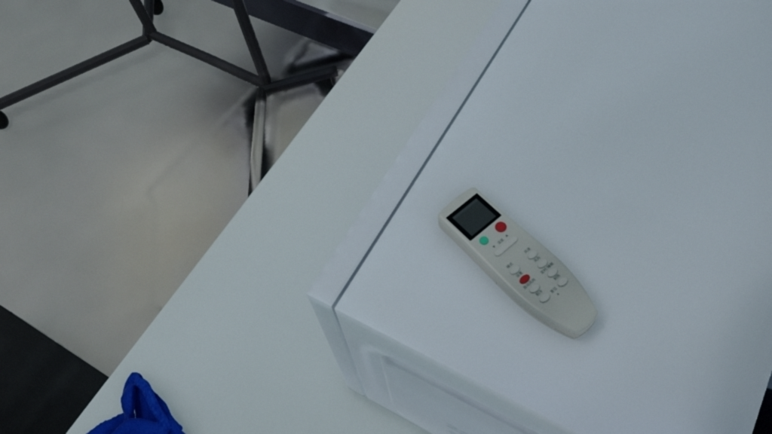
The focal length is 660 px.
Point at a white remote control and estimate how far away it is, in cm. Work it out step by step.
Location: (538, 270)
Edge pixels: (449, 203), (590, 326)
Size in the image = √((590 - 449)² + (326 - 203)²) = 187 px
Physical size ≈ 13.0 cm
Distance = focal length · physical size / size in the image = 660 · 13.0 / 187 = 45.9 cm
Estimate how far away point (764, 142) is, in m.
0.506
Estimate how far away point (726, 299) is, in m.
0.447
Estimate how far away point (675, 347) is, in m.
0.435
